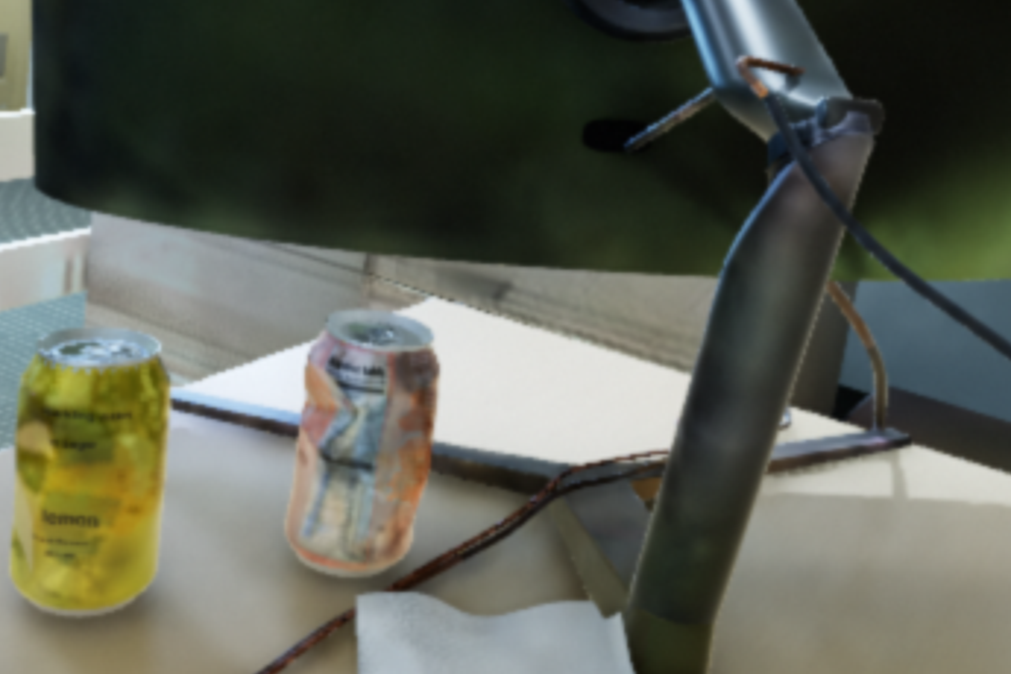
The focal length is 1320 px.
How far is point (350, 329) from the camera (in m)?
0.66
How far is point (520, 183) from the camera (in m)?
0.76
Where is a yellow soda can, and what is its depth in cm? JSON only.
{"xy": [89, 511], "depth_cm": 57.4}
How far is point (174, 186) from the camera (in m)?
0.78
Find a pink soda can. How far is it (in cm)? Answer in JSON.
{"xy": [364, 528], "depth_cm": 63.9}
